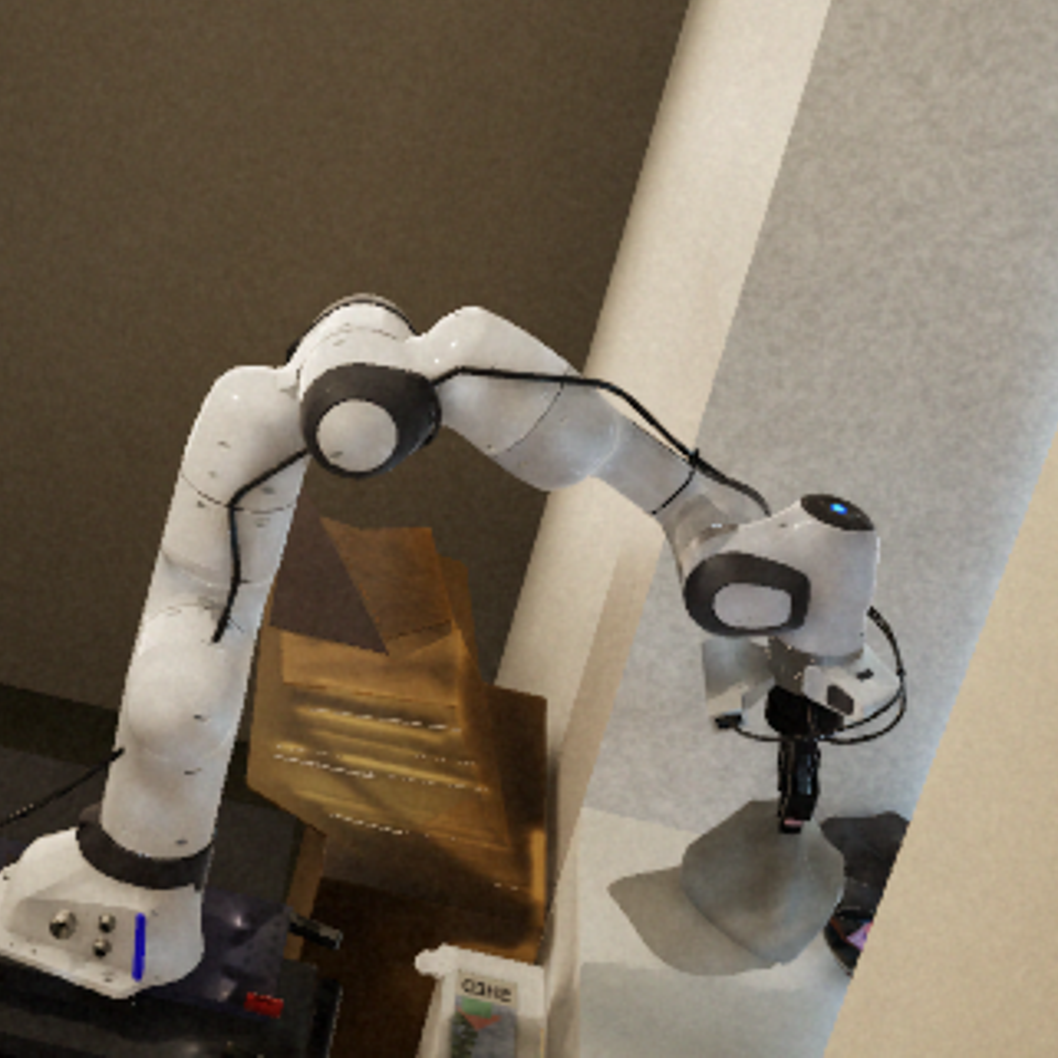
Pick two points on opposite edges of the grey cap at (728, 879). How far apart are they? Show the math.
Physical size ~ 14.4 cm
Edge pixels: (702, 834), (777, 962)
Size in pixels = sqrt((777 - 702)**2 + (962 - 834)**2) = 148 px
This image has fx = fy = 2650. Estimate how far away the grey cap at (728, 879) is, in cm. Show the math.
Depth = focal length * physical size / size in pixels = 2650 * 14.4 / 148 = 257.8 cm
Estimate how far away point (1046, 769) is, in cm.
138.2
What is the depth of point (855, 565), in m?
2.39
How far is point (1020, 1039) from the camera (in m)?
1.32
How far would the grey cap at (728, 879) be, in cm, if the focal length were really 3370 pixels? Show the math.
Depth = focal length * physical size / size in pixels = 3370 * 14.4 / 148 = 327.9 cm
